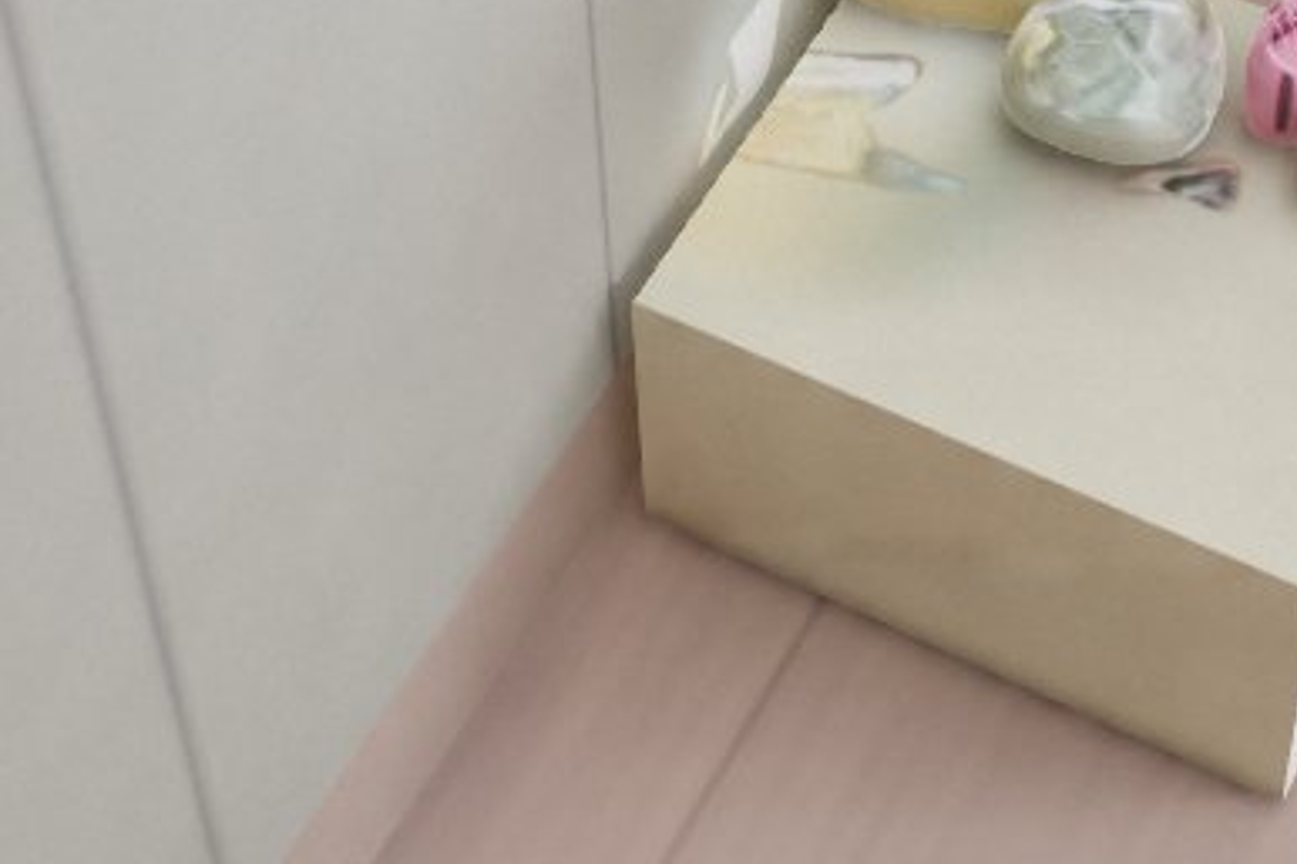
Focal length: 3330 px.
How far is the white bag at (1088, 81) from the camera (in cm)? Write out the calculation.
Real span ≈ 15.2 cm
Endpoints: (1005, 101), (1222, 49)
Span in pixels = sqrt((1222 - 1005)^2 + (101 - 49)^2) = 223 px
Depth = focal length * real span / span in pixels = 3330 * 15.2 / 223 = 227.0 cm
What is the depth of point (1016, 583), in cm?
209.5
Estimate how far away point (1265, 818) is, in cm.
209.7
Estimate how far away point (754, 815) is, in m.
2.10
